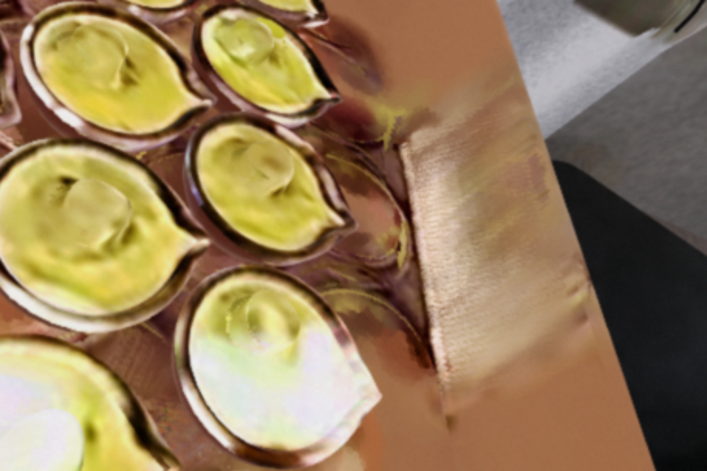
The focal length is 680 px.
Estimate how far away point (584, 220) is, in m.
0.690
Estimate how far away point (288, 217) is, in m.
0.267
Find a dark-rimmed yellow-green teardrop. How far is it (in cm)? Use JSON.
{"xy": [119, 61], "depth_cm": 25.5}
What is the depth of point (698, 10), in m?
0.677
